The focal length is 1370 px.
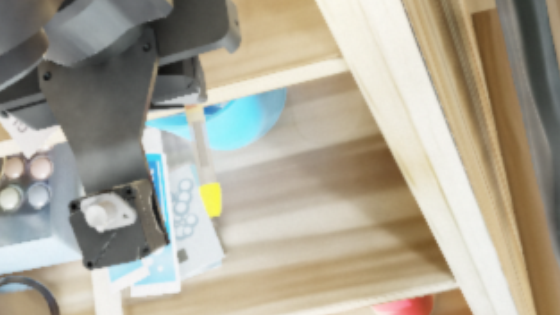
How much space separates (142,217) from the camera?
46.6cm

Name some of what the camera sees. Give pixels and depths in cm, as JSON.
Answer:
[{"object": "pen", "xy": [203, 160], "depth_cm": 58.7}, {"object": "grey card", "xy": [188, 222], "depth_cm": 103.0}]

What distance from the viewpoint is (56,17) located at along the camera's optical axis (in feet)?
1.485

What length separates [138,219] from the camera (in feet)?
1.520

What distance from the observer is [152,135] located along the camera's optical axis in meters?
1.045

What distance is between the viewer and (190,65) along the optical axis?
20.35 inches

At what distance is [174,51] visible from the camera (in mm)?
492

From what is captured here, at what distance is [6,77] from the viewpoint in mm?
385

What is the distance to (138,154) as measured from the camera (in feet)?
1.582

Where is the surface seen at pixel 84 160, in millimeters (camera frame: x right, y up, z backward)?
(-70, -1, -487)
